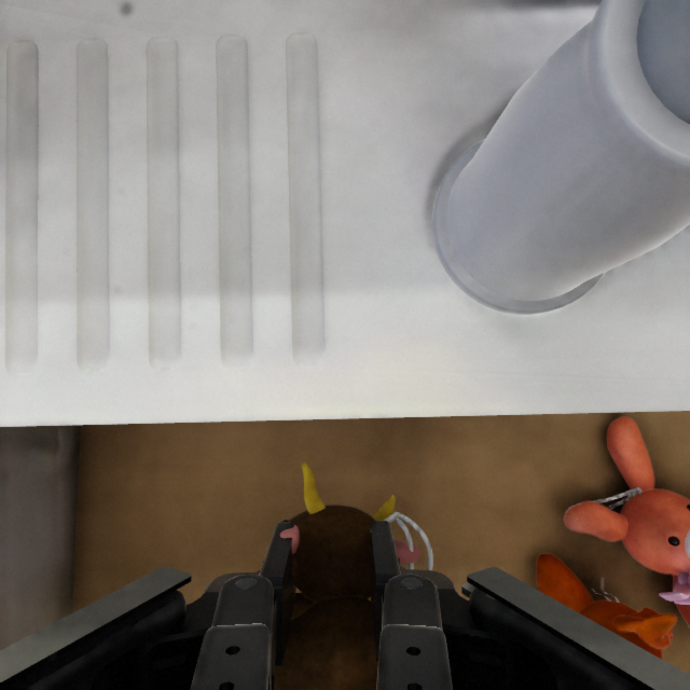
<question>my fingertips and the pink plush toy at column 662, row 550, less than 0.065 m apart?</question>
<answer>no</answer>
